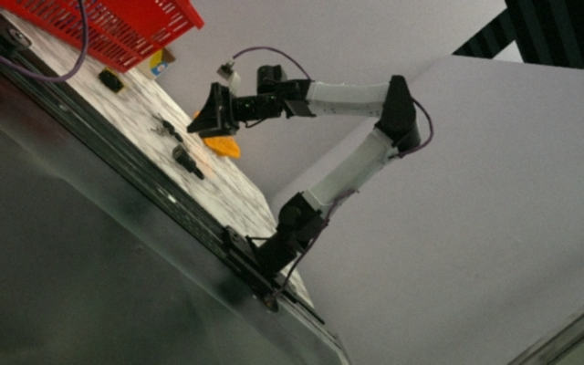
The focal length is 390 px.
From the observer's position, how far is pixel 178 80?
4.375ft

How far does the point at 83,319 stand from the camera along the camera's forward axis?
0.296m

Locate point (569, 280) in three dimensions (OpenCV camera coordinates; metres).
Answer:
(0.491, 0.173, 0.682)

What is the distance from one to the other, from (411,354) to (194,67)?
109.3 cm

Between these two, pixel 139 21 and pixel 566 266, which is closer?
pixel 566 266

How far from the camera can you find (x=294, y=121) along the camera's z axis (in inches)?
59.02

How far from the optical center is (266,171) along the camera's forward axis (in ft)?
5.080

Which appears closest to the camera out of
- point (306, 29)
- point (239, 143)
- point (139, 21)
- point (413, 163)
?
point (139, 21)

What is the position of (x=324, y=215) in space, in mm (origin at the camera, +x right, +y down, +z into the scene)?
(62, 63, 734)

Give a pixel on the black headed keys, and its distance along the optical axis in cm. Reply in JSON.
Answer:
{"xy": [170, 130], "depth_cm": 94.6}

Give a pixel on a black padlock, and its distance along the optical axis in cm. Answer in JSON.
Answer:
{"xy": [186, 162], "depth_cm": 81.9}

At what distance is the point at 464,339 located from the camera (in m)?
0.727

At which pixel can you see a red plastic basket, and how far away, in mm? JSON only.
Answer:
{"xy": [147, 17], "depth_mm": 831}

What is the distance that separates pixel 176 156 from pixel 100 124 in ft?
0.692

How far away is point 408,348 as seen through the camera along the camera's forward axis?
0.785 metres

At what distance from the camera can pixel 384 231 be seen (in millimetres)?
1053

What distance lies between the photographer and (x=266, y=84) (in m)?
0.889

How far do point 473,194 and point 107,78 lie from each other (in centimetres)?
86.8

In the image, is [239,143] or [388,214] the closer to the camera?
[388,214]

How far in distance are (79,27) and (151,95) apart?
344 millimetres
